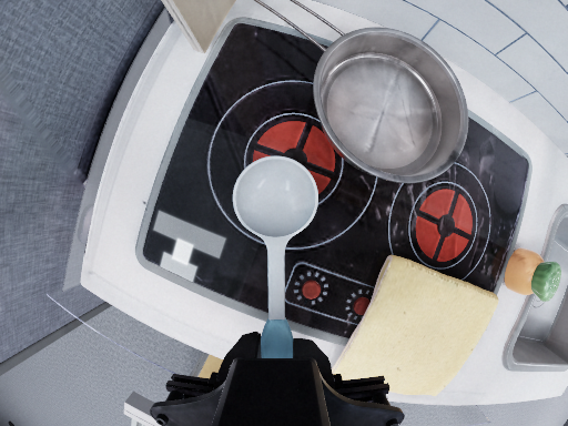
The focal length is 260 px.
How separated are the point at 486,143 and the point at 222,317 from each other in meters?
0.23

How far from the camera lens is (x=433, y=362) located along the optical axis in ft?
0.50

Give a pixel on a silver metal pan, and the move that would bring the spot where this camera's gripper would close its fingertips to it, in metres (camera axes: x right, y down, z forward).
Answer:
(369, 112), offset (0.059, -0.146, 0.014)

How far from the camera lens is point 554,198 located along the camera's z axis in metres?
0.16

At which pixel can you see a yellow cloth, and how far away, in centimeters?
(412, 313), 15.1 centimeters

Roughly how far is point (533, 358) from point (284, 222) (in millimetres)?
336

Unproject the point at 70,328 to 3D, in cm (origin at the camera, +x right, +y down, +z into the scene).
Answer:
(-29.1, 15.8, 25.3)

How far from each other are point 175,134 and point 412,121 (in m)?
0.16

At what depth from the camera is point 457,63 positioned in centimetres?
15.5

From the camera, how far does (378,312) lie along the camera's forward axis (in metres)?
0.15

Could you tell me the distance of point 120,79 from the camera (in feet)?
0.73

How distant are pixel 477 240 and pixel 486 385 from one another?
16.7cm

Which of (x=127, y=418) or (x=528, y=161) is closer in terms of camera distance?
(x=528, y=161)

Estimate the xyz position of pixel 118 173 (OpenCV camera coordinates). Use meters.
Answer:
(-0.121, -0.029, 0.165)

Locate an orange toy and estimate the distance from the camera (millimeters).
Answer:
(531, 274), 135 millimeters

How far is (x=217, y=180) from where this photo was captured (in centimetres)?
16.0

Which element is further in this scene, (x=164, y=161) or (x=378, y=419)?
(x=164, y=161)

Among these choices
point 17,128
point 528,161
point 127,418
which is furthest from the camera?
point 127,418

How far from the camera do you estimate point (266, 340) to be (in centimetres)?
13.2

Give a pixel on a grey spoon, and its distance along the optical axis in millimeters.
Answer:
(270, 212), 138 millimeters

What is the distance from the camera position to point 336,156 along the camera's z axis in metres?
0.16
